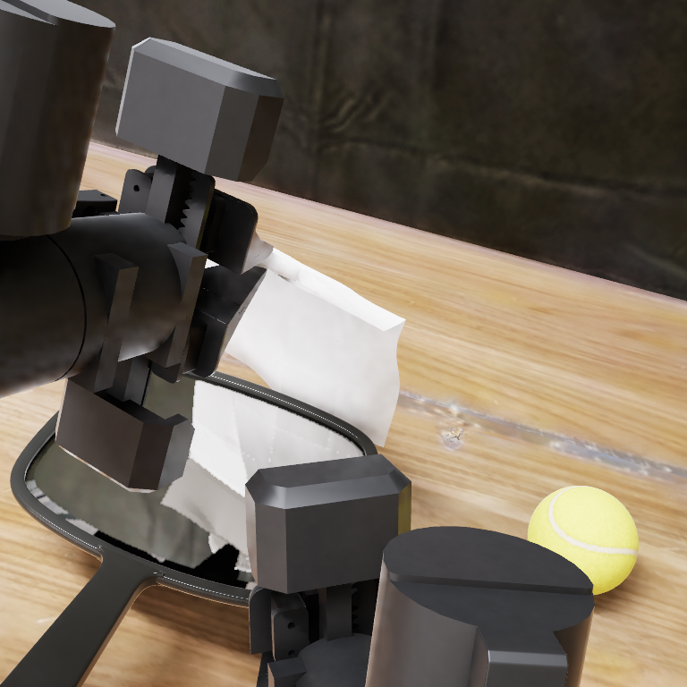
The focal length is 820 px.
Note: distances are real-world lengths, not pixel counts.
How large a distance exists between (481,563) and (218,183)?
68.7 cm

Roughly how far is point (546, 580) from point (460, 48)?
23.92 inches

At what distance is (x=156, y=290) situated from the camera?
0.303 meters

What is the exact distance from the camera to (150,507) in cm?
43.3

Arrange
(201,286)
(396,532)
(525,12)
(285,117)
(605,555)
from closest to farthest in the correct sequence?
(396,532), (201,286), (605,555), (525,12), (285,117)

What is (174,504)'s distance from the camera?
1.436 ft

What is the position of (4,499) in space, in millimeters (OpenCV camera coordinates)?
(-206, 95, 497)

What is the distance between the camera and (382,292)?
73.4cm

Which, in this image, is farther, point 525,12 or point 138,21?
point 138,21

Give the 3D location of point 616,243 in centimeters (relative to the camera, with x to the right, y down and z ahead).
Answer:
(26.9, -9.8, 80.4)

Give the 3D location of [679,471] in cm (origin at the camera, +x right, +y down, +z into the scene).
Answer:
(24.9, 9.5, 60.4)

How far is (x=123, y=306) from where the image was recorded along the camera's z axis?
28.6cm

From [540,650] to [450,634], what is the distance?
2.2 cm

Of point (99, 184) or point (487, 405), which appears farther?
point (99, 184)

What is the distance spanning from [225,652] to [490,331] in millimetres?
377

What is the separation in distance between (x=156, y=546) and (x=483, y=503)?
234mm

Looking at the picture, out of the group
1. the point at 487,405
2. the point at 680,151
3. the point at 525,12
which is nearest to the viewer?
the point at 487,405

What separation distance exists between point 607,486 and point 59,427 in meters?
0.387

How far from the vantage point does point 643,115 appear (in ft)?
2.422

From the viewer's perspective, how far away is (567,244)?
813 mm

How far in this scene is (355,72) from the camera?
0.759 m

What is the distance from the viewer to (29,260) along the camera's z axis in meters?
0.257
